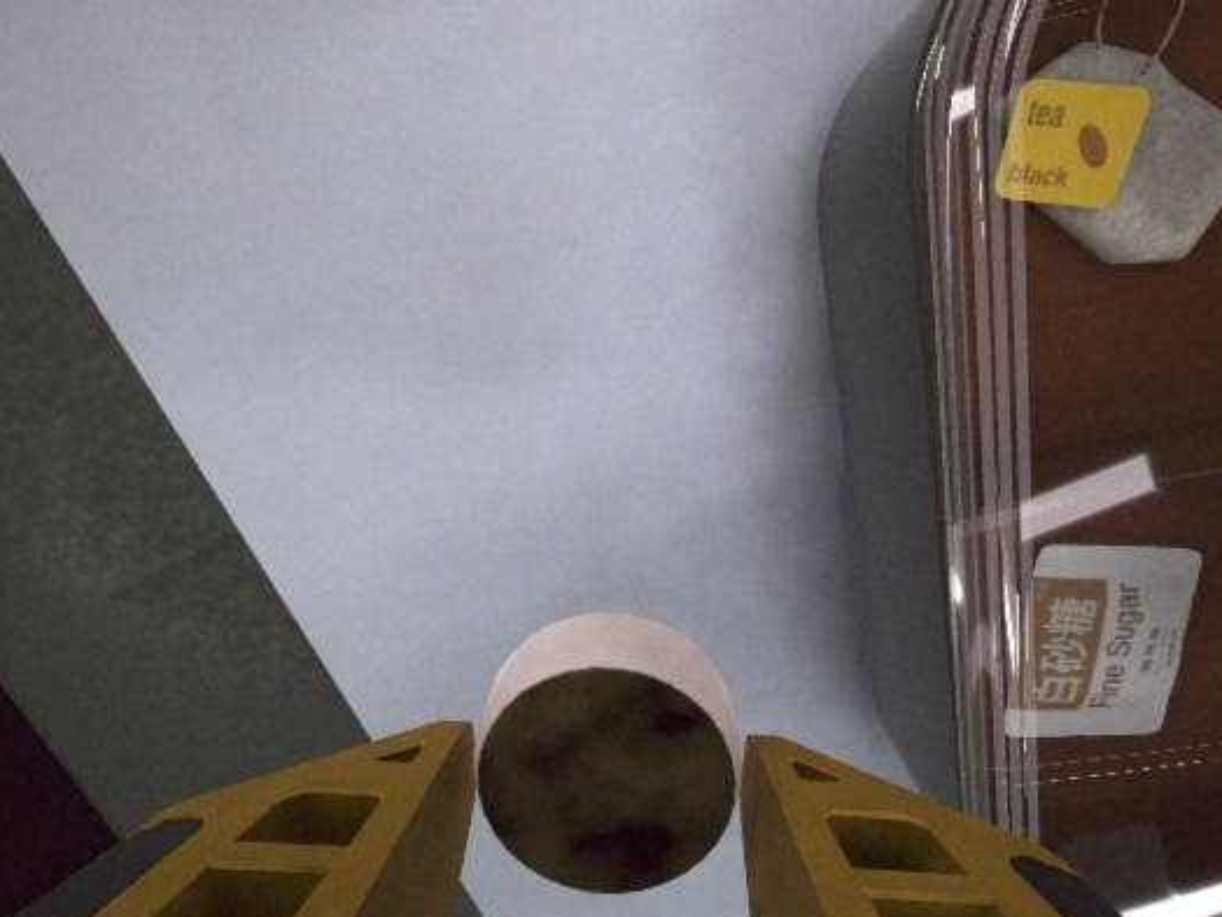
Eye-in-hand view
Give me the width of the short cylinder at pixel (600, 740), please. Report lengths in millimetres.
=> Somewhere near 34 millimetres.
How far from the camera would you say the short cylinder at pixel (600, 740) is in millimetres?
=> Looks like 75 millimetres.
